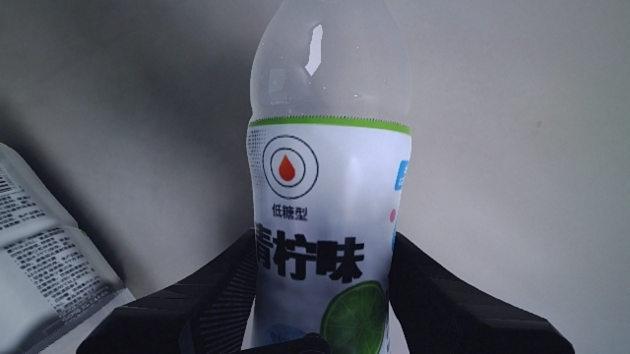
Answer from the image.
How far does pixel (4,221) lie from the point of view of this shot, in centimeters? 13.2 centimeters
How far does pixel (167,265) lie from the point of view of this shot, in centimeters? 17.8 centimeters
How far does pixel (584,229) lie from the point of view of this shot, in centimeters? 16.8 centimeters
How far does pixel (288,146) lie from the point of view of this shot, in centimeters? 7.8 centimeters
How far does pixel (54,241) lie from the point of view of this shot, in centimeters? 14.1 centimeters
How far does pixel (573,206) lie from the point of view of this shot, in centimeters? 16.7 centimeters
